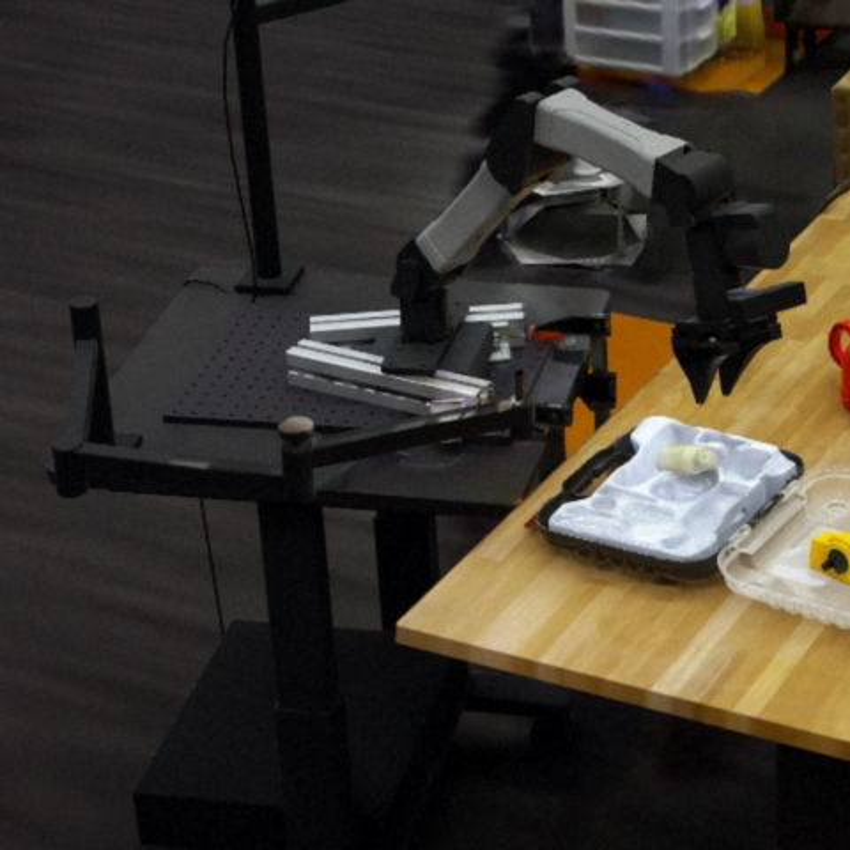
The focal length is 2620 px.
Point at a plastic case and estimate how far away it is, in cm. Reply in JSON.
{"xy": [788, 579], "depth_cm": 292.2}
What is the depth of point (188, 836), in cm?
353.5
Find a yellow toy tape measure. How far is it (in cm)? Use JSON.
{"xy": [833, 553], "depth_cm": 290.0}
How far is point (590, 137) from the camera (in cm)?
297.8
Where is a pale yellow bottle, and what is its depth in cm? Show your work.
Position in the image: (672, 457)
Opposite edges: (655, 459), (717, 459)
Size in pixels = 717 − 655 = 62 px
True size ≈ 7.7 cm
Distance = focal length × true size ÷ size in pixels = 2620 × 7.7 ÷ 62 = 325.4 cm
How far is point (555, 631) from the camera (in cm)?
286.2
